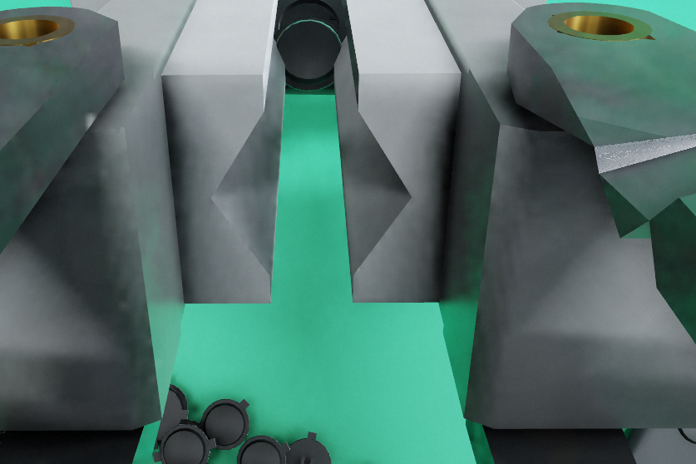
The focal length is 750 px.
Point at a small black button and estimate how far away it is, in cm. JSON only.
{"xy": [323, 41], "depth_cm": 11.0}
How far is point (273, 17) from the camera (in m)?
0.073
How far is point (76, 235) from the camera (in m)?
0.047
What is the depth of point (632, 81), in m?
0.038
